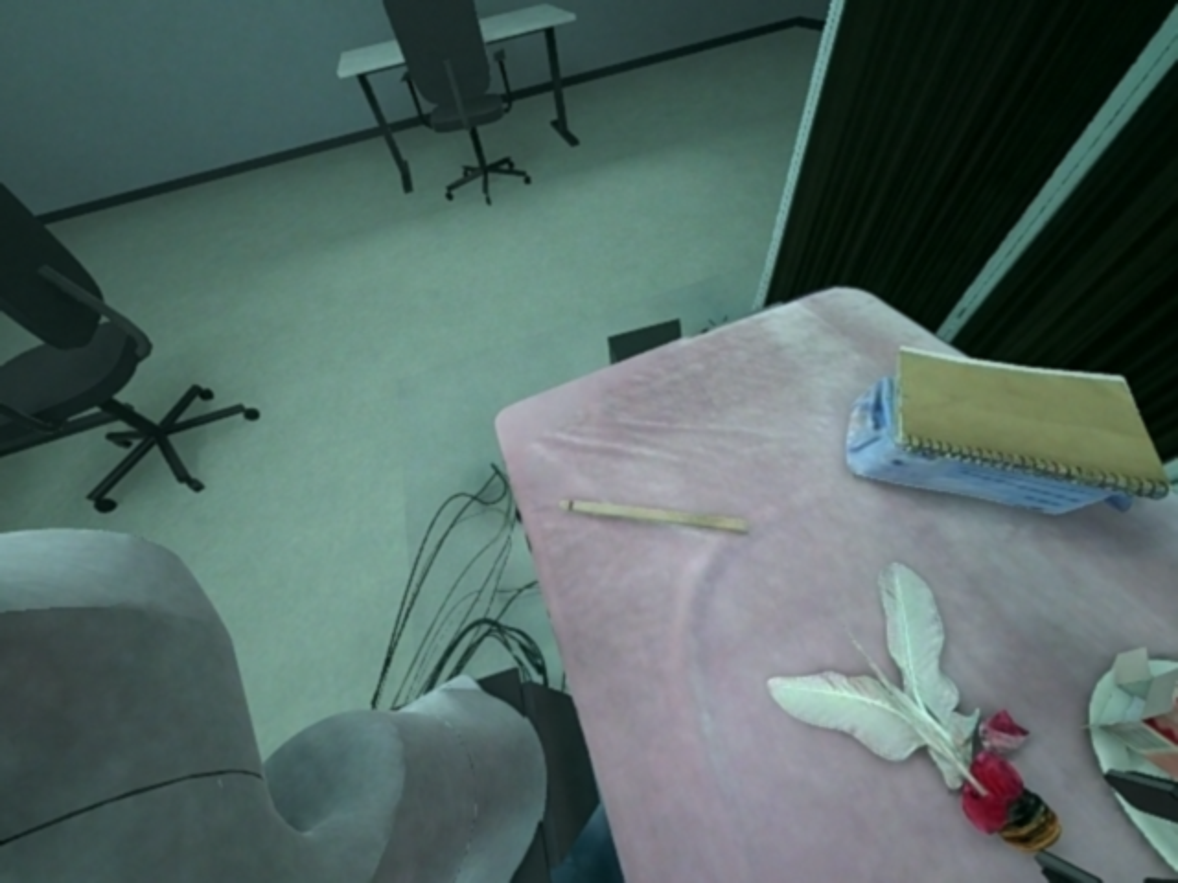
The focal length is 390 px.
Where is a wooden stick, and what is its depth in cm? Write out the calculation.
Pixel: (731, 525)
Edges: (559, 504), (749, 526)
Span in the image = √((749 − 559)² + (526 − 504)²) = 191 px
True span ≈ 23.4 cm
Distance = focal length × true span / span in the image = 390 × 23.4 / 191 = 47.8 cm
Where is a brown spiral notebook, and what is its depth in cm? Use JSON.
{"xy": [961, 396], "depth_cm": 43.1}
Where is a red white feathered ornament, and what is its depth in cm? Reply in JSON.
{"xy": [983, 808], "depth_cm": 29.9}
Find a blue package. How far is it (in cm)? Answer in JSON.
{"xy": [880, 455], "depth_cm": 44.2}
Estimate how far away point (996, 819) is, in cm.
29.6
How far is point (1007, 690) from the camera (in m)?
0.36
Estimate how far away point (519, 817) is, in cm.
31.8
